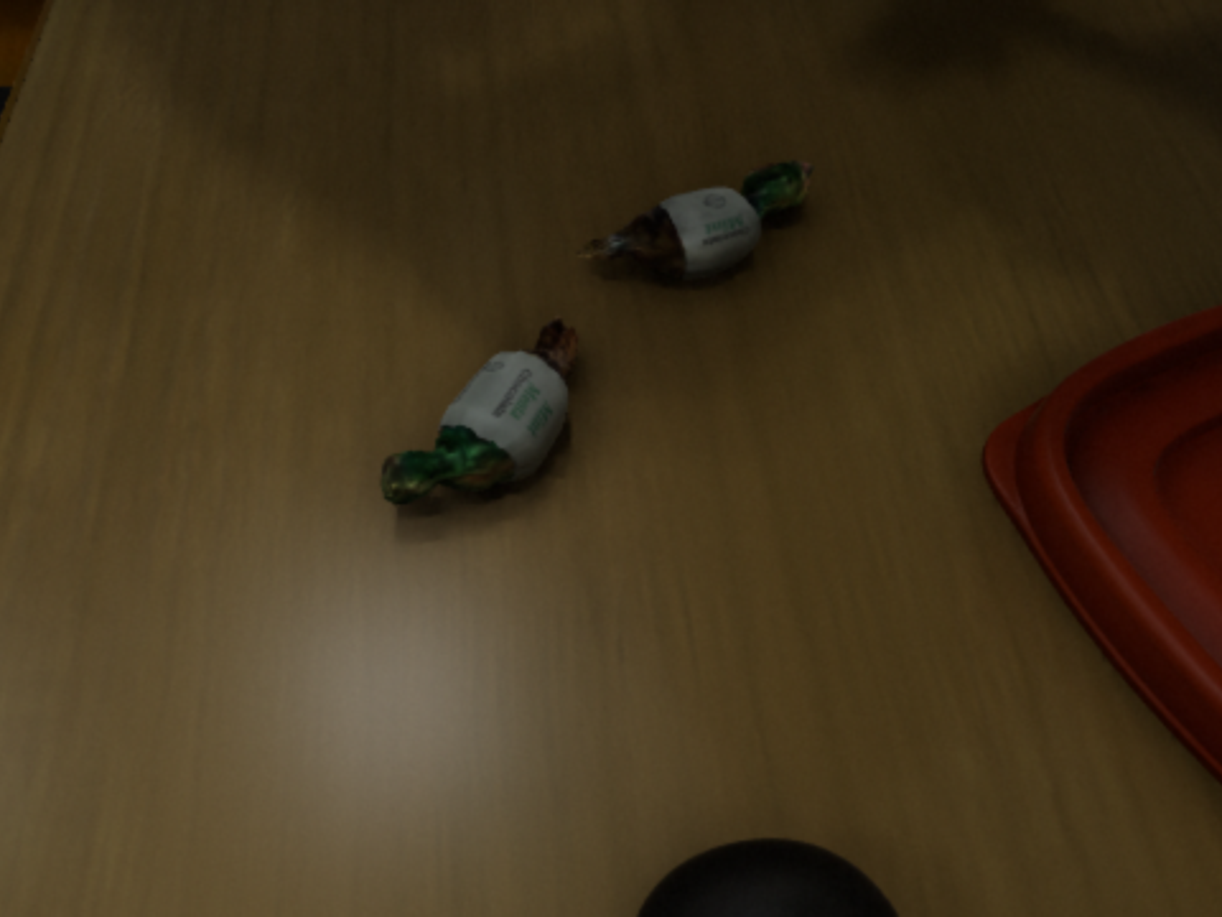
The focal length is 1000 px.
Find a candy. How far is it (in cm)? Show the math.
Position in the image: (714, 233)
Endpoints: (690, 193), (717, 272)
Span in pixels = √((717 − 690)² + (272 − 193)²) = 83 px
Real span ≈ 1.9 cm
Depth = focal length × real span ÷ span in pixels = 1000 × 1.9 ÷ 83 = 22.9 cm
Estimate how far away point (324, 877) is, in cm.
16.0
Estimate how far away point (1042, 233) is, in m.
0.25
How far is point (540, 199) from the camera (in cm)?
25.1
